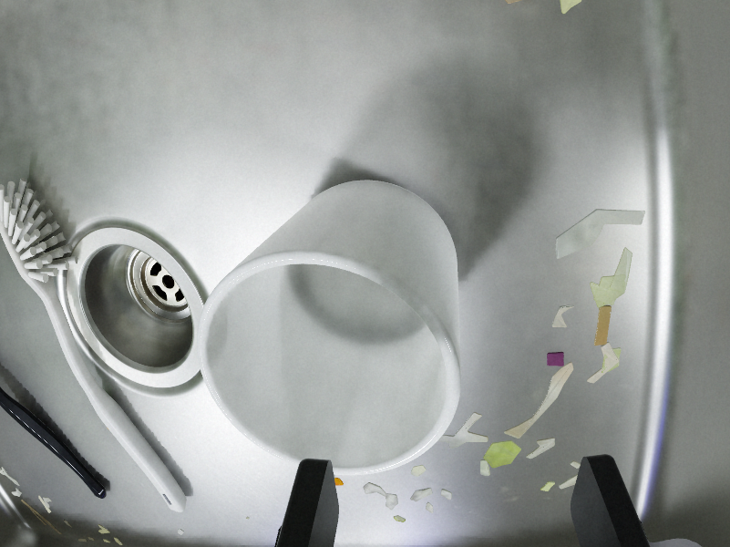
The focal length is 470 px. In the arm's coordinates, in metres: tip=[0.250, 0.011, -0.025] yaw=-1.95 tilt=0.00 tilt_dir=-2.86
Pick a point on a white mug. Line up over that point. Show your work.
White mug: pixel (379, 352)
Where the gripper would land: (450, 403)
Gap right in the image ≈ -0.030 m
Gap up in the image ≈ -0.032 m (as if seen from straight overhead; perspective puts the point's pixel above the landing spot)
Image right, in the arm's axes = (cos(yaw), sin(yaw)) = (cos(-1.95), sin(-1.95)) = (-0.370, -0.929)
Image up, in the arm's axes = (-sin(yaw), cos(yaw)) = (0.929, -0.370)
Move = gap right * image right + gap up * image up = -0.030 * (-0.370, -0.929) + (-0.032) * (0.929, -0.370) = (-0.019, 0.040) m
New position = tip + move = (0.250, 0.011) + (-0.019, 0.040) = (0.231, 0.051) m
Length of the move = sqrt((-0.019)^2 + 0.040^2) = 0.044 m
Lined up before moving (within 0.02 m)? 0.044 >= 0.02, so no
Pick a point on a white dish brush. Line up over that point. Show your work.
White dish brush: pixel (26, 231)
Where the gripper would land: (450, 403)
Gap right in the image ≈ -0.246 m
Gap up in the image ≈ 0.024 m
Image right, in the arm's axes = (cos(yaw), sin(yaw)) = (cos(-1.95), sin(-1.95)) = (-0.370, -0.929)
Image up, in the arm's axes = (-sin(yaw), cos(yaw)) = (0.929, -0.370)
Move = gap right * image right + gap up * image up = -0.246 * (-0.370, -0.929) + 0.024 * (0.929, -0.370) = (0.113, 0.220) m
New position = tip + move = (0.250, 0.011) + (0.113, 0.220) = (0.363, 0.231) m
Length of the move = sqrt(0.113^2 + 0.220^2) = 0.247 m
Lined up before moving (within 0.02 m)? 0.247 >= 0.02, so no
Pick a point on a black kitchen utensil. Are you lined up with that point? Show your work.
Black kitchen utensil: pixel (16, 411)
Where the gripper would land: (450, 403)
Gap right in the image ≈ -0.332 m
Gap up in the image ≈ -0.127 m
Image right, in the arm's axes = (cos(yaw), sin(yaw)) = (cos(-1.95), sin(-1.95)) = (-0.370, -0.929)
Image up, in the arm's axes = (-sin(yaw), cos(yaw)) = (0.929, -0.370)
Move = gap right * image right + gap up * image up = -0.332 * (-0.370, -0.929) + (-0.127) * (0.929, -0.370) = (0.005, 0.355) m
New position = tip + move = (0.250, 0.011) + (0.005, 0.355) = (0.255, 0.366) m
Length of the move = sqrt(0.005^2 + 0.355^2) = 0.355 m
Lined up (within 0.02 m)? 0.355 >= 0.02, so no
